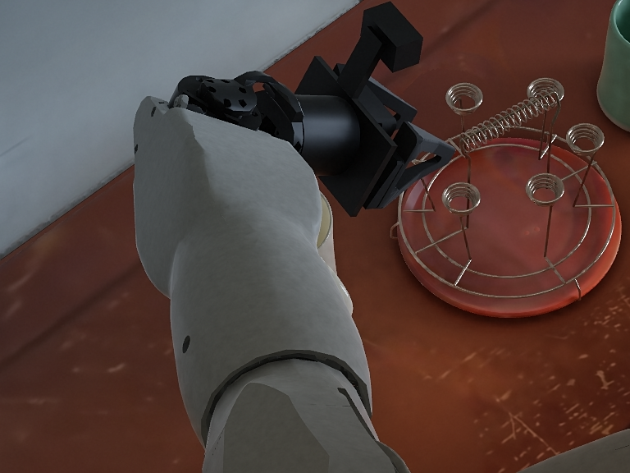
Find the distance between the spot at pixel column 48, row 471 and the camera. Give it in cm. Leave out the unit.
158
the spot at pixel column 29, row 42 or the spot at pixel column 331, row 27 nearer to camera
spot at pixel column 29, row 42
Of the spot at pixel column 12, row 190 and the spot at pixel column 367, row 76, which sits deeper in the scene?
spot at pixel column 12, row 190
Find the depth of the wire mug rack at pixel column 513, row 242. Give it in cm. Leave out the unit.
168
